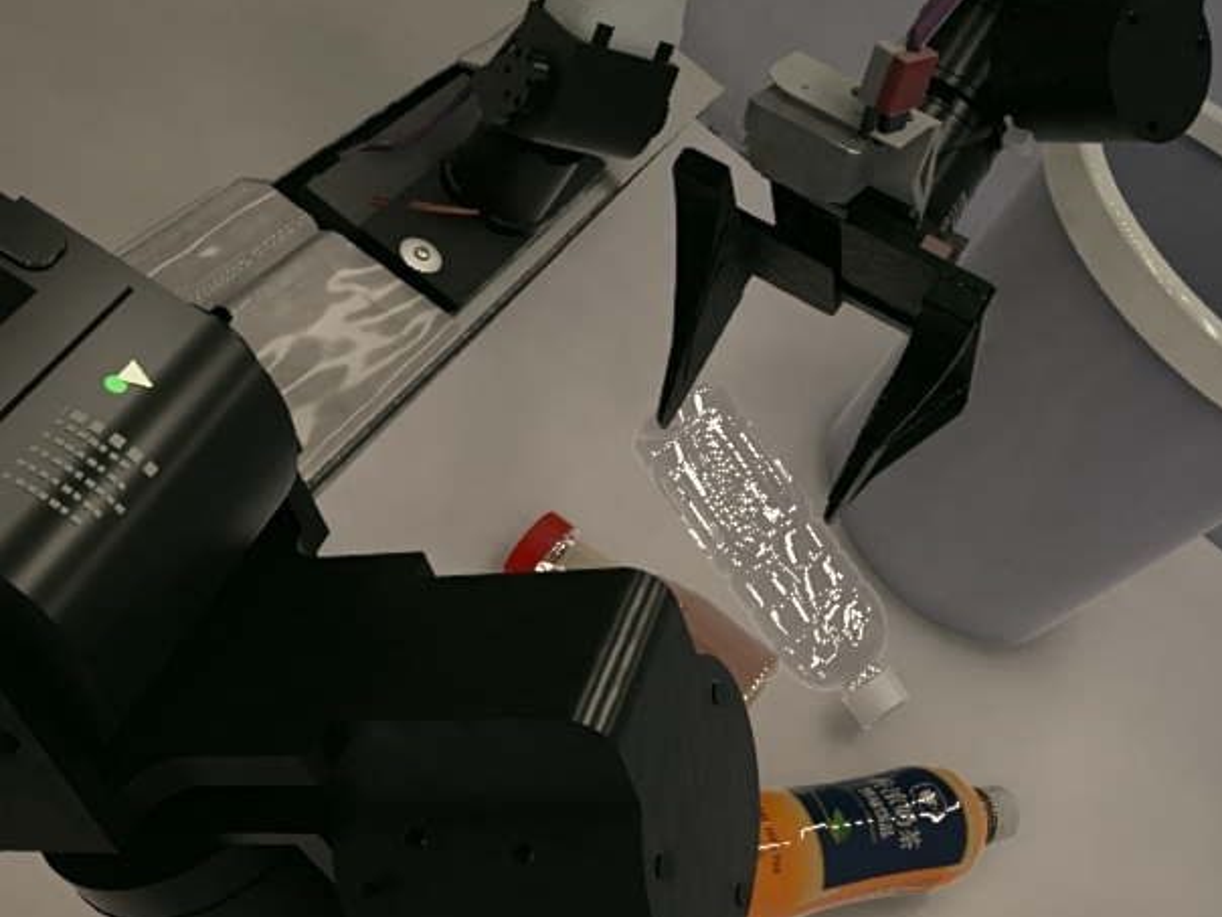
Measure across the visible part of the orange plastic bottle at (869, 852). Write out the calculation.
Actual size ~ 5.9 cm
Edges: (857, 777), (877, 898)
Size in the image = sqrt((877 - 857)**2 + (898 - 777)**2) = 123 px
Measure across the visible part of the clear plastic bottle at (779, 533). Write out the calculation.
Actual size ~ 6.3 cm
Edges: (720, 575), (813, 510)
Size in the image = sqrt((813 - 720)**2 + (575 - 510)**2) = 113 px
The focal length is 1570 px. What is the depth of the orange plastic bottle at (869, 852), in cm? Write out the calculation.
Depth = focal length * actual size / size in the image = 1570 * 5.9 / 123 = 75.3 cm
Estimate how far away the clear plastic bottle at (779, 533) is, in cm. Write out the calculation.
Depth = focal length * actual size / size in the image = 1570 * 6.3 / 113 = 87.5 cm
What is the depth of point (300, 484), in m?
0.30
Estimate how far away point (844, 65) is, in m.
1.13
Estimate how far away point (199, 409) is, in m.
0.26
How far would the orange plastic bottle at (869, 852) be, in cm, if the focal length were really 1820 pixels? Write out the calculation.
Depth = focal length * actual size / size in the image = 1820 * 5.9 / 123 = 87.3 cm
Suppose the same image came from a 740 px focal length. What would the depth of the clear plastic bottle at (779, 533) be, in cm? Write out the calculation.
Depth = focal length * actual size / size in the image = 740 * 6.3 / 113 = 41.3 cm
